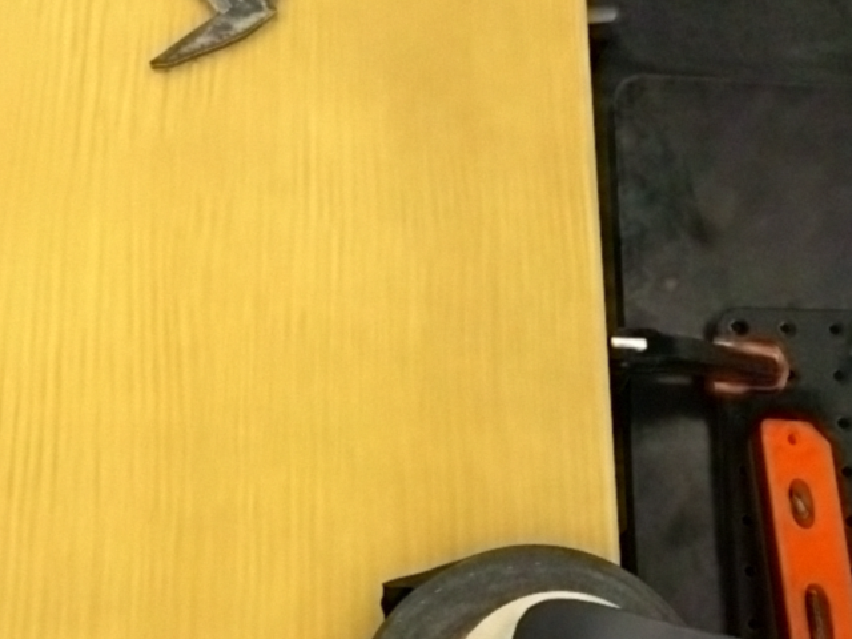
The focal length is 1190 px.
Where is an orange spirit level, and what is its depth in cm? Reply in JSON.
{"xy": [804, 621], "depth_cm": 54.1}
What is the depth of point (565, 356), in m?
0.488
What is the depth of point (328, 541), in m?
0.457
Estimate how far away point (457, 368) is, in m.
0.483
